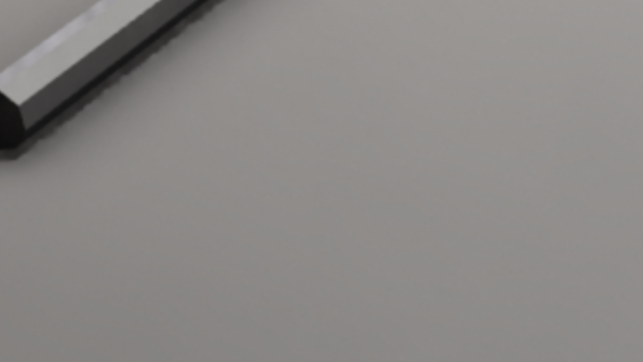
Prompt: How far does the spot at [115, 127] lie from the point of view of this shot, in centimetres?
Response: Approximately 28.0 cm.

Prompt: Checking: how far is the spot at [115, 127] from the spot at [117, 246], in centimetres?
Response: It's about 2.3 cm.

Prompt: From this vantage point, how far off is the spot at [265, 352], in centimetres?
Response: About 24.6 cm.

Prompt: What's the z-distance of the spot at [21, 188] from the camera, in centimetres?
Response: That's 26.8 cm.

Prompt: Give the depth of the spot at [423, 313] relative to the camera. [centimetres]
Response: That's 25.3 cm.

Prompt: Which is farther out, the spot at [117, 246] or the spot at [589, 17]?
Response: The spot at [589, 17] is deeper.

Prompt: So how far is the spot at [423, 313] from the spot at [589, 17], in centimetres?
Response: ~6.4 cm

